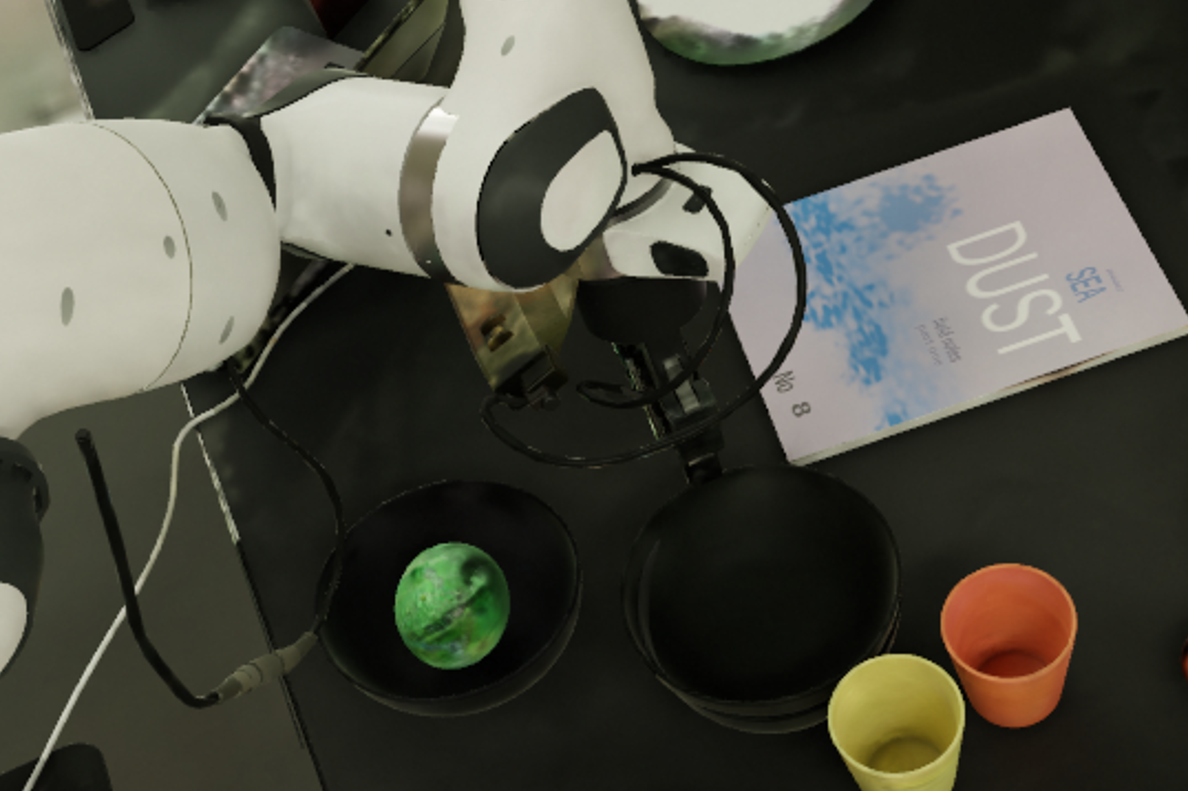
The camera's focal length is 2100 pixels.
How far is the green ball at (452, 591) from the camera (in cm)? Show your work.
Physical size ≈ 7.9 cm
Edge pixels: (452, 543), (452, 669)
Size in the image = 669 - 543 = 126 px
Distance from the camera = focal length * physical size / size in the image = 2100 * 7.9 / 126 = 131.7 cm
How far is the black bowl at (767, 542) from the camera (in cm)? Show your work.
Physical size ≈ 16.9 cm
Edge pixels: (620, 589), (900, 589)
Size in the image = 900 - 620 = 280 px
Distance from the camera = focal length * physical size / size in the image = 2100 * 16.9 / 280 = 126.8 cm
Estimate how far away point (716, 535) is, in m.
1.332
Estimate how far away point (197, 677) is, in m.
2.275
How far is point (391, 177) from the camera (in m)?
1.021
